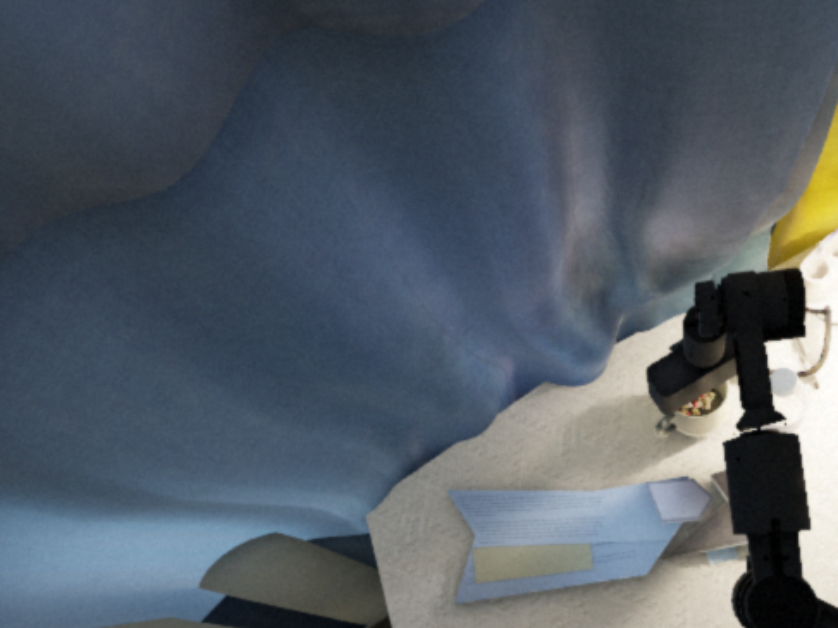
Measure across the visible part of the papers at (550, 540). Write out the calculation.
Actual size: about 29.7 cm
Opposite edges: (471, 546), (676, 533)
Size in pixels = sqrt((676 - 471)^2 + (546 - 533)^2) = 205 px
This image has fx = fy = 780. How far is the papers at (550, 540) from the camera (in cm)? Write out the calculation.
Depth = focal length * actual size / size in pixels = 780 * 29.7 / 205 = 113.0 cm
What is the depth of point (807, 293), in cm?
112.9
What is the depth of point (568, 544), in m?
1.13
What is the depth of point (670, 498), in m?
1.10
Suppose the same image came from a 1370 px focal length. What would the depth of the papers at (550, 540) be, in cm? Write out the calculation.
Depth = focal length * actual size / size in pixels = 1370 * 29.7 / 205 = 198.5 cm
